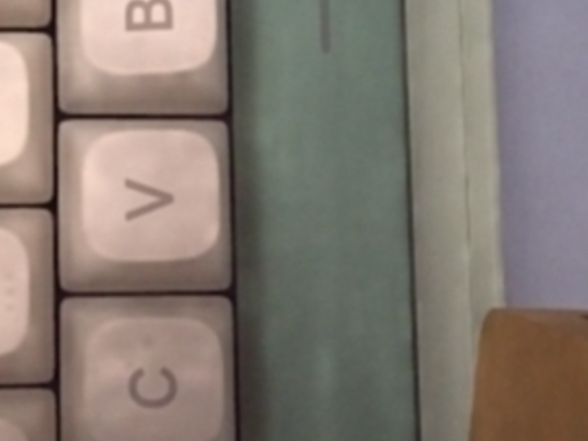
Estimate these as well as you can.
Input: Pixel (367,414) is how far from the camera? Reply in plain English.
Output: It's about 13.5 cm away.
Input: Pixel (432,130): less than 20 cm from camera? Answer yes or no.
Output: yes
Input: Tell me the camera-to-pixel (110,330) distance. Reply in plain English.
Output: 13.2 cm or so.
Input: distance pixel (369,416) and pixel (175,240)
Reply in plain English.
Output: It's about 2.6 cm.
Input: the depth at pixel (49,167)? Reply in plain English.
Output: About 13.9 cm.
